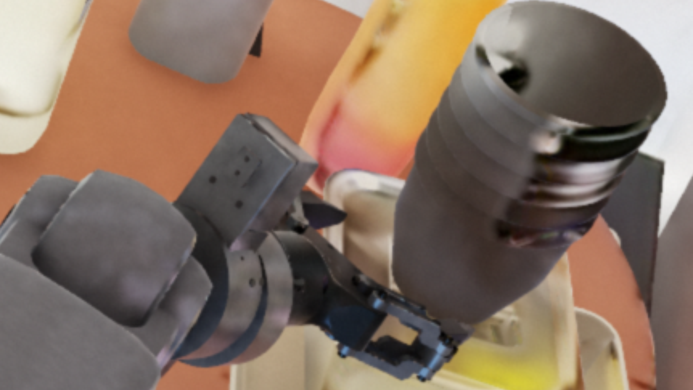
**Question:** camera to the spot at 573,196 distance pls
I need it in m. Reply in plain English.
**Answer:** The camera is 1.40m from the spot at 573,196.

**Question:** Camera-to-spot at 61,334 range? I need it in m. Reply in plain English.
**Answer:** 1.07m.

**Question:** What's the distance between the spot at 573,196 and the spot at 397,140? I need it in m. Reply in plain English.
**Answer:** Around 0.29m.

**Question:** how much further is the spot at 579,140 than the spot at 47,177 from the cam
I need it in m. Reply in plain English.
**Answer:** It's 0.19m farther away.

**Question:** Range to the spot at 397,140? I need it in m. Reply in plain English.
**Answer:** Maybe 1.68m.

